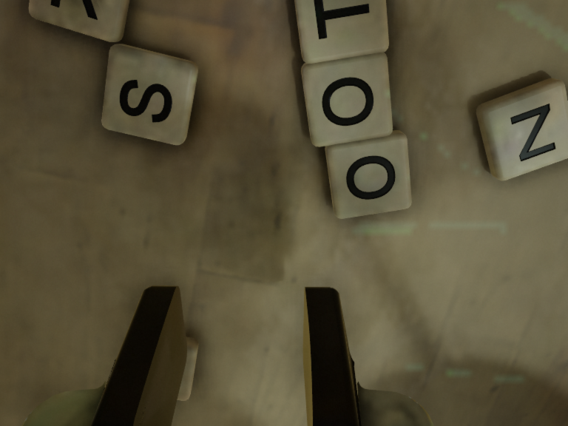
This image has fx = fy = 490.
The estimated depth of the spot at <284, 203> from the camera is 0.124 m.
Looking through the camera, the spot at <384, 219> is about 0.126 m away.
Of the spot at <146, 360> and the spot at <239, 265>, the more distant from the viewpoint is the spot at <239, 265>.
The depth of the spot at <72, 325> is 0.137 m.
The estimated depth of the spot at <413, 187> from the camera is 0.123 m.
